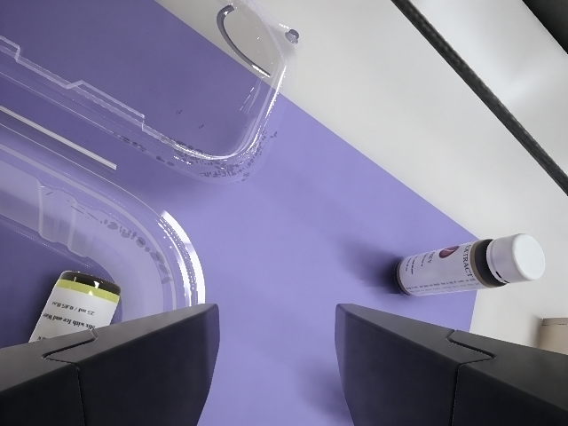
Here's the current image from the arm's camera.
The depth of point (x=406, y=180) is 10.4 inches.
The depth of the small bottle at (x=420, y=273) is 8.4 inches.
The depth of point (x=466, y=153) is 11.8 inches.
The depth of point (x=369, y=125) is 10.4 inches.
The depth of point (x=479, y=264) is 7.1 inches.
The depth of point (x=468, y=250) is 7.4 inches.
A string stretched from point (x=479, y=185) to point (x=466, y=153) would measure 1.1 inches.
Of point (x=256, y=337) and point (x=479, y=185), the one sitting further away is point (x=479, y=185).
